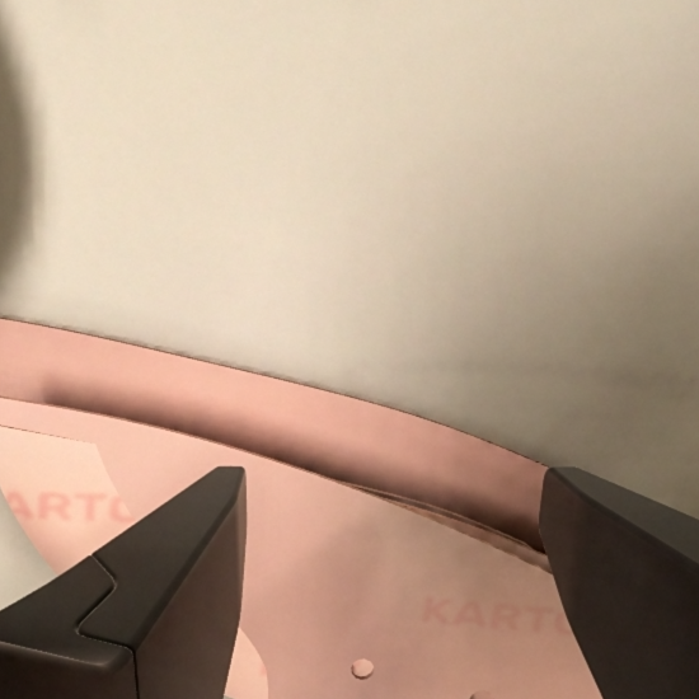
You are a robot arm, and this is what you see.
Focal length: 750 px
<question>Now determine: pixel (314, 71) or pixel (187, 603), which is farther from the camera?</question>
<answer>pixel (314, 71)</answer>
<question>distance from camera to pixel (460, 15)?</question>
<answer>about 13.3 cm</answer>
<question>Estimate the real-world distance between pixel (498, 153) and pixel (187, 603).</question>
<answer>about 10.1 cm</answer>
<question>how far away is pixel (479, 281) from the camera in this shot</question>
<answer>about 14.4 cm</answer>
